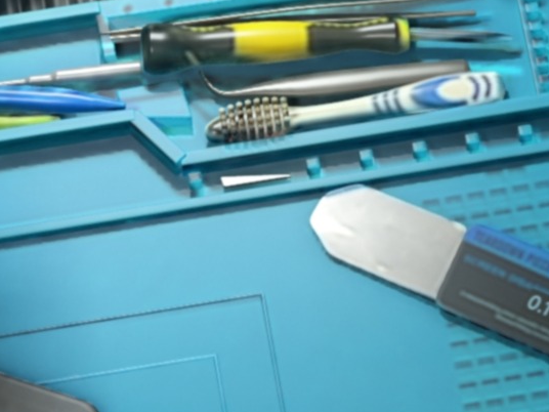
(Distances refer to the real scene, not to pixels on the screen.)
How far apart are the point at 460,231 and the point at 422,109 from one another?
0.051 m

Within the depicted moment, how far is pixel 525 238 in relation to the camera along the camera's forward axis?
156.2cm

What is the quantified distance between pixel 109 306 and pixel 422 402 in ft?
0.395

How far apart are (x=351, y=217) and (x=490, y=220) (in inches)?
2.00

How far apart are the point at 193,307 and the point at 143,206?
0.044m

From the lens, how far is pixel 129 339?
60.95 inches

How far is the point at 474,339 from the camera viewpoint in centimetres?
154.4

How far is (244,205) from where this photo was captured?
1572 millimetres

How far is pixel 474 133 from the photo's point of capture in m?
1.576

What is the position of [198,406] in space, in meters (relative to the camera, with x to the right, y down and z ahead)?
(-0.028, 0.072, 1.535)

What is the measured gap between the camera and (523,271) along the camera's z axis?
61.11 inches

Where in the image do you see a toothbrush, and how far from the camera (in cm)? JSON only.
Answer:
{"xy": [390, 106], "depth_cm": 157.9}

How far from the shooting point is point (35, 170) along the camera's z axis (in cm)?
158.1

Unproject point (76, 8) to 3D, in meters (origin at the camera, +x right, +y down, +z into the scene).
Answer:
(-0.074, -0.074, 1.599)

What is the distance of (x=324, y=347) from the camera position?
1.544m
